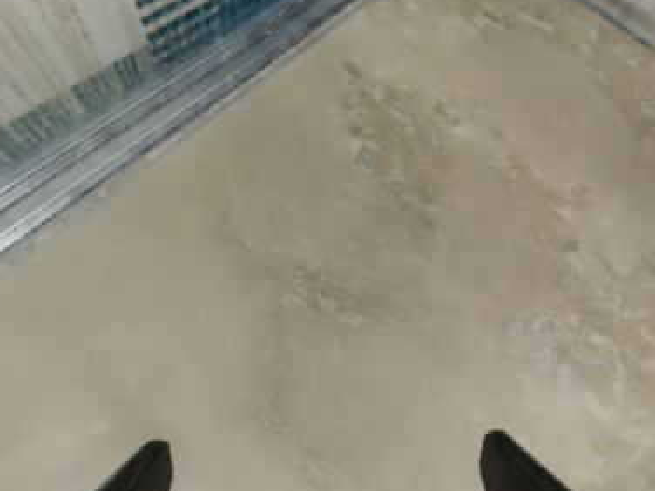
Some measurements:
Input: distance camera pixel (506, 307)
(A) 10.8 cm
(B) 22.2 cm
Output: B
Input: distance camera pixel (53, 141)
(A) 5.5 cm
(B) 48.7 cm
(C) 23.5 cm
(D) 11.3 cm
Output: C
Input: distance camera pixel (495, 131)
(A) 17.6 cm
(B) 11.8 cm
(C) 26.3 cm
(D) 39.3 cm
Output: C
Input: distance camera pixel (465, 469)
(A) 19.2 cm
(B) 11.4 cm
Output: A
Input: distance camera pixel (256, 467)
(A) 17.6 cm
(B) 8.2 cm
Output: A
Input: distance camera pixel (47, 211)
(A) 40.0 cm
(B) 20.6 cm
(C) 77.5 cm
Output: B
